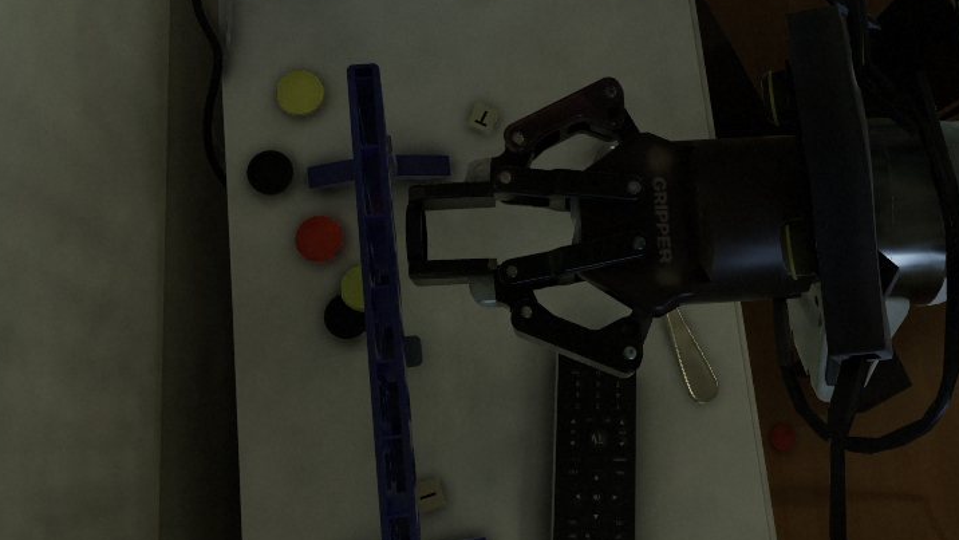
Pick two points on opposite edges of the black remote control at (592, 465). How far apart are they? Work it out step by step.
Real size ≈ 5.6 cm
Edges: (553, 465), (635, 466)
Size in pixels = √((635 − 553)² + (466 − 465)²) = 82 px
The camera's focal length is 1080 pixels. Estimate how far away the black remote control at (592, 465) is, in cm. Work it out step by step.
Distance = focal length × real size ÷ size in pixels = 1080 × 5.6 ÷ 82 = 73.8 cm
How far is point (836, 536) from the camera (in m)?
0.38
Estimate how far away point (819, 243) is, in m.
0.39
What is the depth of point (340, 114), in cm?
78.2
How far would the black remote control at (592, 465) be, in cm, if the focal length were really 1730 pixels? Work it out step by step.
Distance = focal length × real size ÷ size in pixels = 1730 × 5.6 ÷ 82 = 118.1 cm
